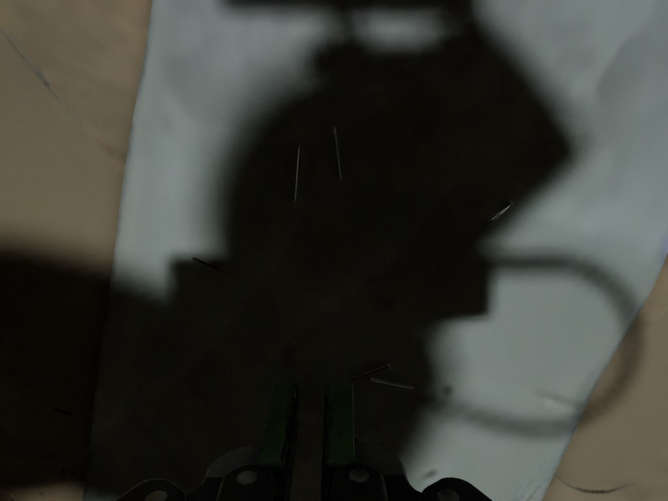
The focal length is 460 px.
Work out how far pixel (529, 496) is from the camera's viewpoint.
about 24.4 cm

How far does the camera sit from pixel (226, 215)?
about 20.4 cm

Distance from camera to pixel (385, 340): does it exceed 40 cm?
no

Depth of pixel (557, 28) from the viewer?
about 18.4 cm

